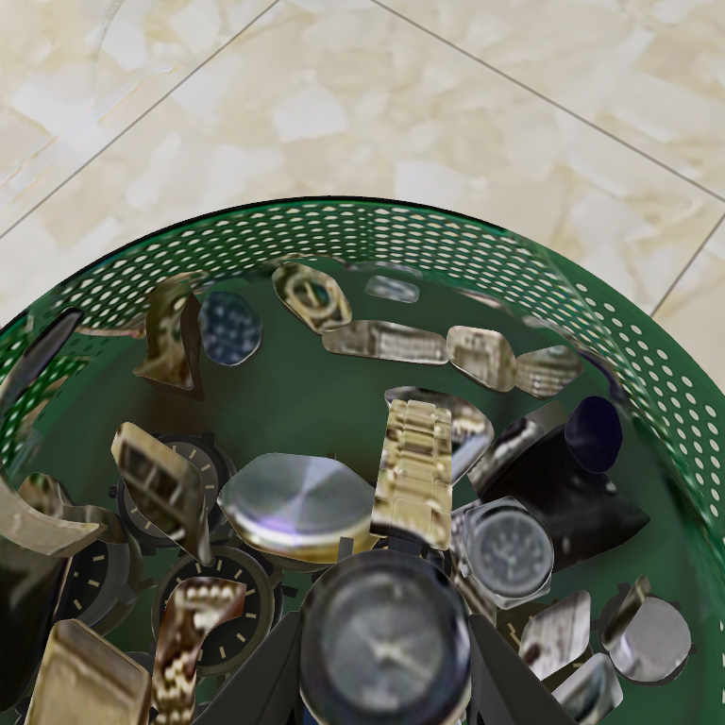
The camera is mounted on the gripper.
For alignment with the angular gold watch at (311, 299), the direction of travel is left.
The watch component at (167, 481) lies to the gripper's left.
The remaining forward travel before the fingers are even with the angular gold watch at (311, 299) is twelve centimetres.
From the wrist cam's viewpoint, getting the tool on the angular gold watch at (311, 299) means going up.
